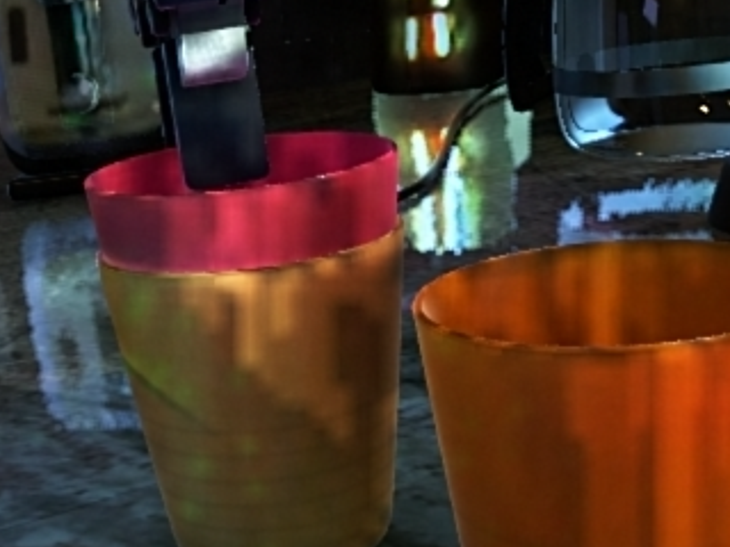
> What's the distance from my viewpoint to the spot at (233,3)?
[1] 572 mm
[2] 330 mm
2
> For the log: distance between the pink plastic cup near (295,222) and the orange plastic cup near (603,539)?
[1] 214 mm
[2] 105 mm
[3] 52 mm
2
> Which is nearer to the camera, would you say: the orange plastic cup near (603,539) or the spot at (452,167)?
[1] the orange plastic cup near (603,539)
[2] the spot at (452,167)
1
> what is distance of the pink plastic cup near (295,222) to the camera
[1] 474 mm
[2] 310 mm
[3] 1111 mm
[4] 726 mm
2
